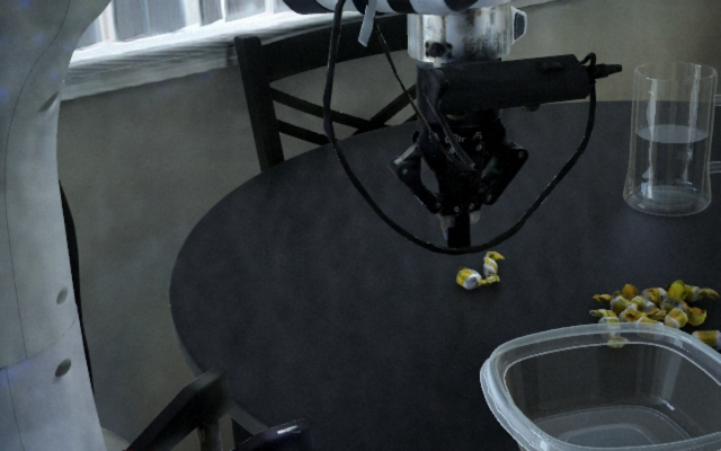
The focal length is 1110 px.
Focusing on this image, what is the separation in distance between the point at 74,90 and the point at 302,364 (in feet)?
2.12

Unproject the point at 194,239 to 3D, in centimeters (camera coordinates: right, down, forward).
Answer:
(-18.0, 1.5, 120.1)

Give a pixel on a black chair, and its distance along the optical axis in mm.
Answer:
(286,50), 1529 mm

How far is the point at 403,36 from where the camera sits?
5.465ft

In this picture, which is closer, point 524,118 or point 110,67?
point 110,67

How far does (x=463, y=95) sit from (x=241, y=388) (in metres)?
0.29

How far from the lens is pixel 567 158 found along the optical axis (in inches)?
55.54

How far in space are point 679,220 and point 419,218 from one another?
0.926 ft

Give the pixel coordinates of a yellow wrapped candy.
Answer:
[675, 319]

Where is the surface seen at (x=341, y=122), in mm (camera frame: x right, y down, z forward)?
(-27, -152, 1633)

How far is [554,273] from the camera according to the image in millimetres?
1086

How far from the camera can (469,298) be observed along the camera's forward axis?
41.00 inches

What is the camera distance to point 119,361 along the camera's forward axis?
159.0cm

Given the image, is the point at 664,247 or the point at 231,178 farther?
the point at 231,178

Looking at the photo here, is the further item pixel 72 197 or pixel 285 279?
pixel 72 197

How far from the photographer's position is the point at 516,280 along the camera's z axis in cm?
107.5

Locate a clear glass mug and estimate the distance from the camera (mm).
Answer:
(661, 165), 1198 mm

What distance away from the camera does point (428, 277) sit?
108.7 centimetres

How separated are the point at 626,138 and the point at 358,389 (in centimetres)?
73.1

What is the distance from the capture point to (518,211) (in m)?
1.25
